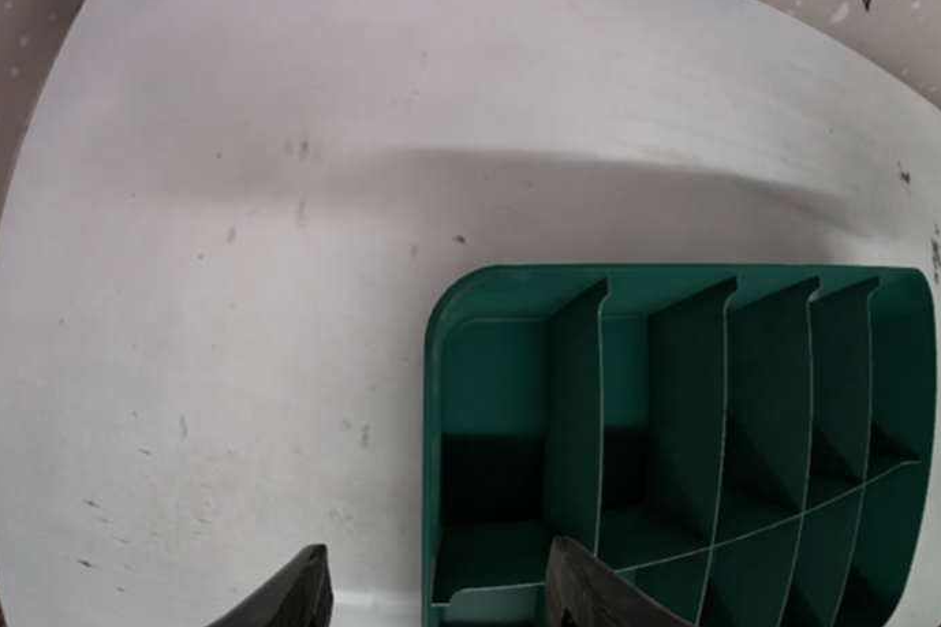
Before approaching pixel [806, 350], the arm must first move 17.7 centimeters right and 0.3 centimeters up.
The Euclidean distance from the gripper fingertips to pixel [221, 174] is 22.7 centimeters.
The off-center distance of pixel [738, 123] from the gripper centerline is 21.4 centimeters right.
Counting only the direction the gripper points, pixel [806, 350] is ahead of the jaw tips by 9.0 centimeters.
Judging by eye, pixel [738, 123] is 25.8 centimeters from the camera.
